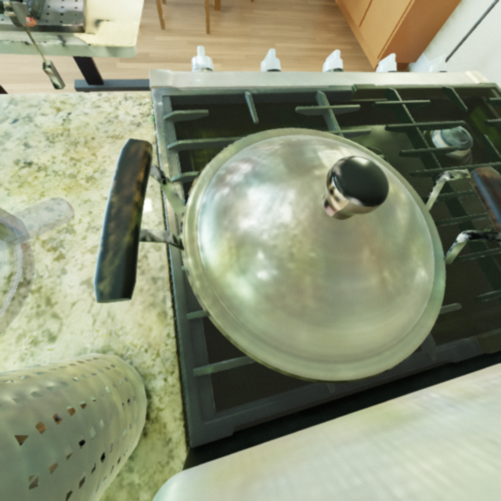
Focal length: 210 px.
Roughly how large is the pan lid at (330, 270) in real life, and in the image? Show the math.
True size ≈ 26.8 cm
Edges: (215, 155), (412, 352)
Size in the image = √((412 − 215)² + (352 − 155)²) = 279 px
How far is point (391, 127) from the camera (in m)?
0.383
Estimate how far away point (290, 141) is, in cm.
22.8
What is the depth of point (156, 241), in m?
0.169
